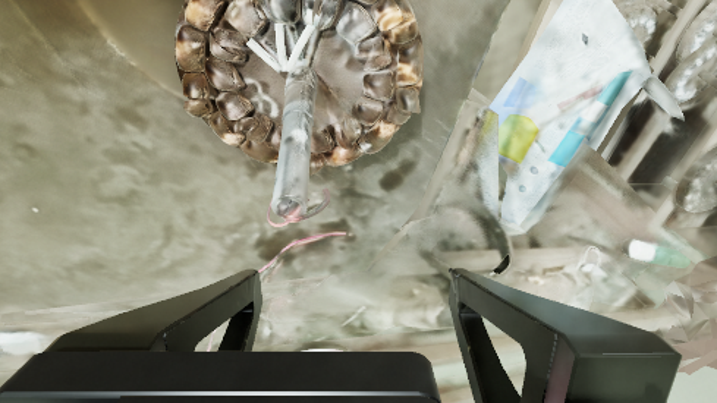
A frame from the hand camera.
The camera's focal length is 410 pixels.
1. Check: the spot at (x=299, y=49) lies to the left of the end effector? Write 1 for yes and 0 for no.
1
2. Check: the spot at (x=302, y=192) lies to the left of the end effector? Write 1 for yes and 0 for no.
1
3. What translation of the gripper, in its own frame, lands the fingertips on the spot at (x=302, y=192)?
left: 0.022 m, then up: 0.023 m, then forward: 0.034 m
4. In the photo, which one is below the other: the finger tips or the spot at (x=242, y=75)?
the finger tips
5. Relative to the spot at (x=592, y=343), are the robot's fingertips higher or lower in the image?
higher
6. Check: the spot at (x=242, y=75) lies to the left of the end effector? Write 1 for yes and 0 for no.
1
